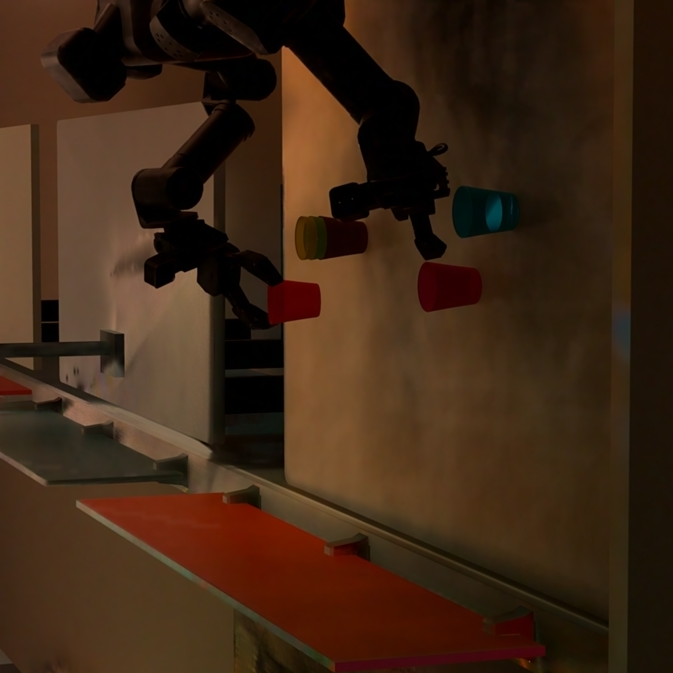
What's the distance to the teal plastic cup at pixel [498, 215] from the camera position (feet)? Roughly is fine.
10
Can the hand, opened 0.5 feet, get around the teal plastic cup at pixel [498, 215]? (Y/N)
Y
